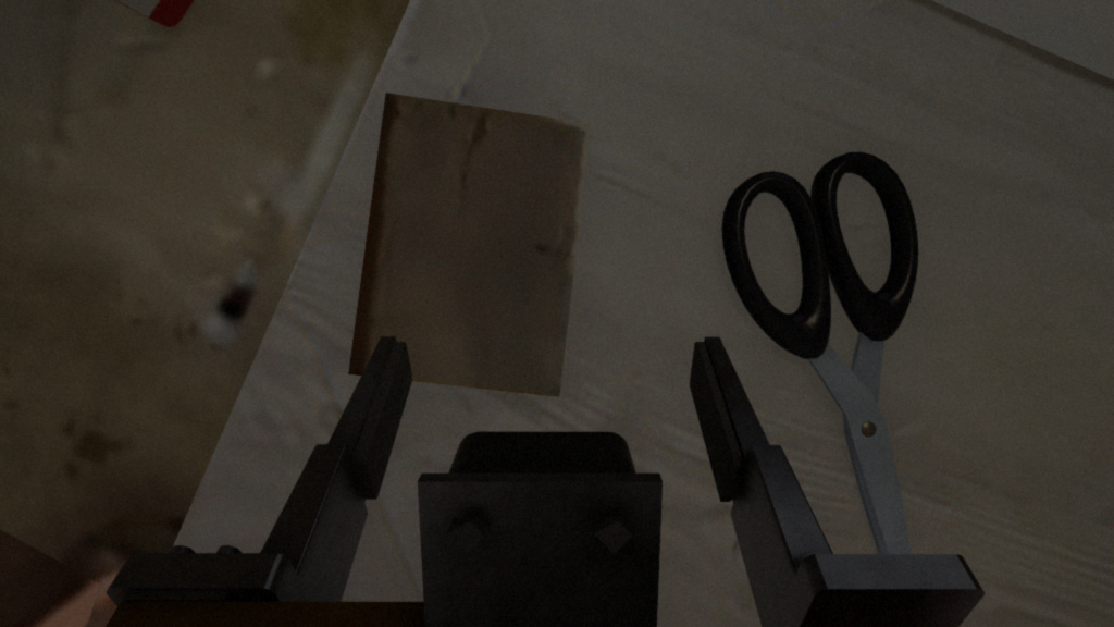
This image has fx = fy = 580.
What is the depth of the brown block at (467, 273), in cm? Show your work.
Actual size ~ 9.2 cm
Edges: (453, 385), (488, 107)
Apparent size = sqrt((488 - 453)**2 + (385 - 107)**2) = 280 px
Distance = focal length * actual size / apparent size = 580 * 9.2 / 280 = 19.1 cm
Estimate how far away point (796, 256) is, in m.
0.231
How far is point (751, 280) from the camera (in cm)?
21.7
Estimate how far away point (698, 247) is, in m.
0.228
